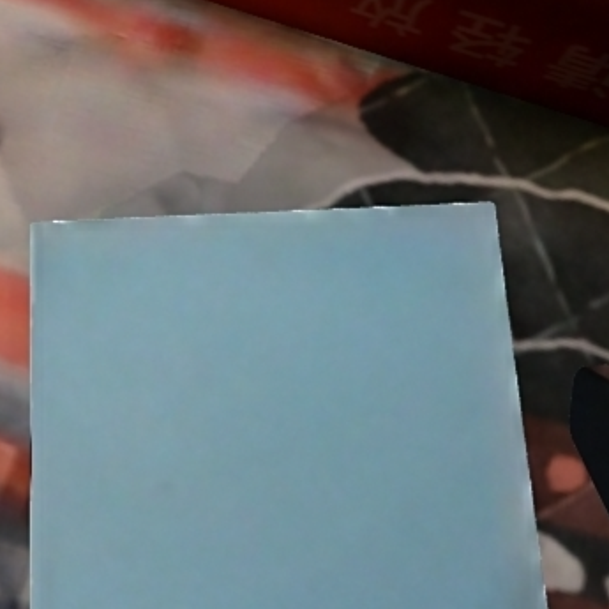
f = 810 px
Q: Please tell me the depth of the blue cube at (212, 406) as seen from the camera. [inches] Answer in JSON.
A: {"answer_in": 3.8}
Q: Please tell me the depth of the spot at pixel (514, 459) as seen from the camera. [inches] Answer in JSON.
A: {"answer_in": 3.9}
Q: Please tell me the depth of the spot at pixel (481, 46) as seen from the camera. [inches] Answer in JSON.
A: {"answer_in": 6.2}
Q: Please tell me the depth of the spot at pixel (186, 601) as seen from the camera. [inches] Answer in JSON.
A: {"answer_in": 3.6}
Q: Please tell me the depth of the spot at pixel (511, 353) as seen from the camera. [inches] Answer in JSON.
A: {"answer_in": 4.0}
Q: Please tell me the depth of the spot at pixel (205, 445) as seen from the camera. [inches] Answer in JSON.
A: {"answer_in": 3.7}
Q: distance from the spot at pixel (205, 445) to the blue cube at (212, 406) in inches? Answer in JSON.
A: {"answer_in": 0.2}
